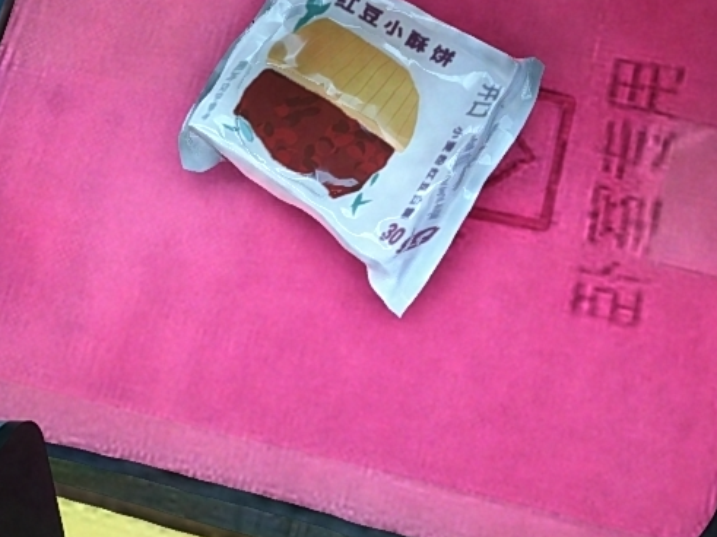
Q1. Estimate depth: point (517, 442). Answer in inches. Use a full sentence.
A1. Along the camera's viewing axis, point (517, 442) is 10.1 inches out.

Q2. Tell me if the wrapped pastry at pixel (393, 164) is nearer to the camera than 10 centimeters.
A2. Nope.

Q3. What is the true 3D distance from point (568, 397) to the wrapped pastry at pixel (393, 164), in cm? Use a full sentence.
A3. The wrapped pastry at pixel (393, 164) lies at a distance from point (568, 397) of about 9.9 centimeters.

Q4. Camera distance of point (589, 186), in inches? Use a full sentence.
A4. The camera is separated from point (589, 186) by 10.6 inches.

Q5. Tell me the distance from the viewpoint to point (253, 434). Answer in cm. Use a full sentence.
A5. Point (253, 434) has a depth from the camera of 26.4 centimeters.

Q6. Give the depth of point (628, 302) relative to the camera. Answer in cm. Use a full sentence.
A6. The depth of point (628, 302) is 26.2 centimeters.

